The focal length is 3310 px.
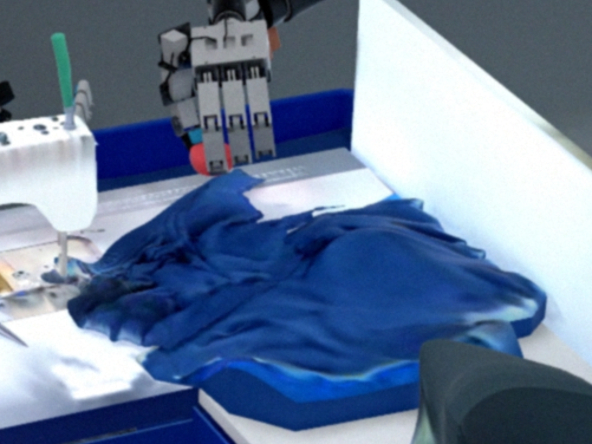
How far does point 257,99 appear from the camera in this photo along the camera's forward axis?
429.6 centimetres

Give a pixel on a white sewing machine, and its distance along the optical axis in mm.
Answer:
(49, 162), 4176 mm

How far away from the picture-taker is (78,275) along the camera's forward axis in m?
4.32

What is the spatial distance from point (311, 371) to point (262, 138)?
41.2 cm

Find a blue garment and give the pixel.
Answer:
(200,241)

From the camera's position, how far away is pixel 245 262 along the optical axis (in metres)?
4.32

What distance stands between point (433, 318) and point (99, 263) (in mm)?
465

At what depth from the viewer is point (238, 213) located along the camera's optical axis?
4464mm

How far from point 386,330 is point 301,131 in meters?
1.48

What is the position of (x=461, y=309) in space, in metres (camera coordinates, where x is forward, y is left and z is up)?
(4.203, -0.210, -0.112)

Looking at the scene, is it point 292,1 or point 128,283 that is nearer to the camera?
point 128,283

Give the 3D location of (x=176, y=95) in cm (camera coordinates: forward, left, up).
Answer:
(440.7, 15.9, 16.9)

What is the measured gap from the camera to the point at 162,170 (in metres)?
5.51

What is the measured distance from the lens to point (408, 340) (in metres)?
4.12

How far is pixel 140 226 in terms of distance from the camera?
4.43 metres

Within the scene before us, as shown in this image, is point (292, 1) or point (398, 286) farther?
point (292, 1)

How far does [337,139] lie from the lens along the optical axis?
5.59m

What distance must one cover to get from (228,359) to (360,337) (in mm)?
189
